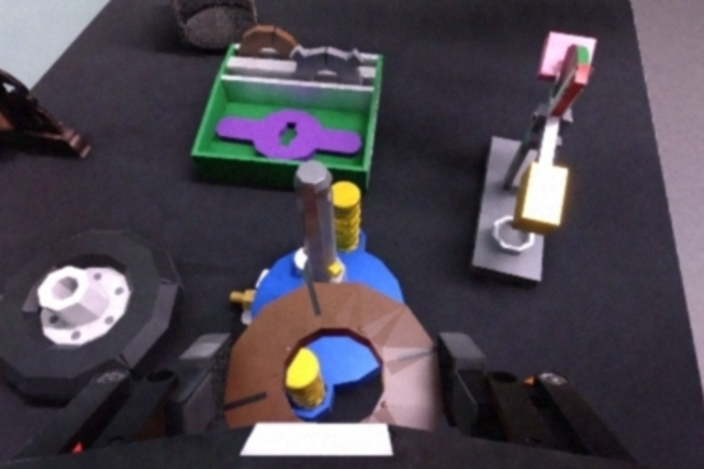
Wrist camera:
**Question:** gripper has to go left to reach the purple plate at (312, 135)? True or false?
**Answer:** true

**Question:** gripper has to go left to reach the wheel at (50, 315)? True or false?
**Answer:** true

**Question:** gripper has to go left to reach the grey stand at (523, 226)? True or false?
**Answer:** false

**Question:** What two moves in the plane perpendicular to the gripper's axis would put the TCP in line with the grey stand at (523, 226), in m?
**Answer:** 0.110 to the right, 0.027 up

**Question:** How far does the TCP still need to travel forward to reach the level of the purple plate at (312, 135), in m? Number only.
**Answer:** 0.252

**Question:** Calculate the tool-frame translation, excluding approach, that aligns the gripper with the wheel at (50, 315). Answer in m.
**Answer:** 0.191 to the left, 0.031 down

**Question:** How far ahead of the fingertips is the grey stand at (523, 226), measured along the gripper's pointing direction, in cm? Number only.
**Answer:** 14.6

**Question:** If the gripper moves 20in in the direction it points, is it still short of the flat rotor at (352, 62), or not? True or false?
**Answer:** false

